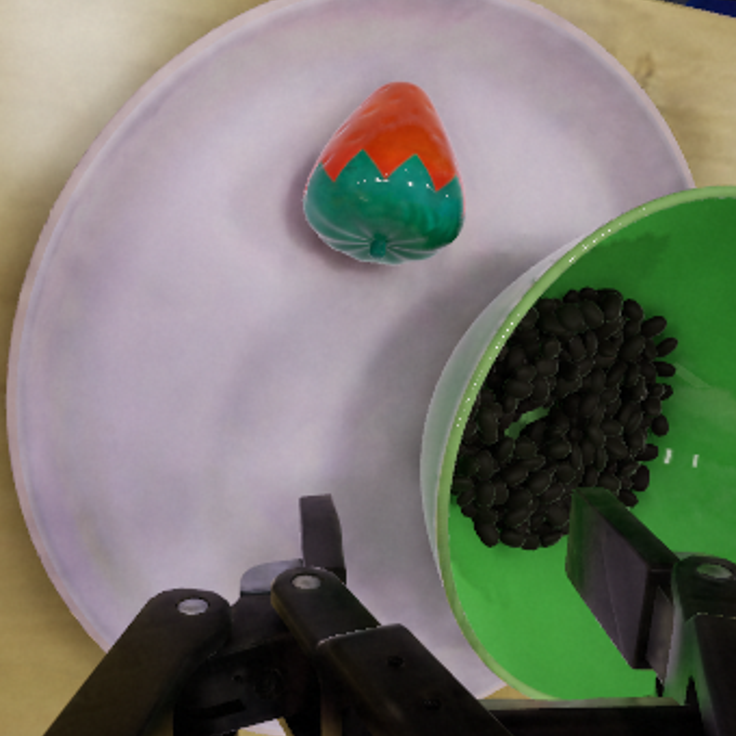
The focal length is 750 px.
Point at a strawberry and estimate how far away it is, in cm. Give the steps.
Location: (379, 208)
Opposite edges: (331, 247), (446, 132)
Apparent span = √((446 - 331)² + (247 - 132)²) = 163 px
True span ≈ 4.4 cm
Distance from the camera = focal length × true span / apparent span = 750 × 4.4 / 163 = 20.2 cm
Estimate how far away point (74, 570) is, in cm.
23.0
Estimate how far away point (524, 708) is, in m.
0.095
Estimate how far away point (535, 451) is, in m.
0.267
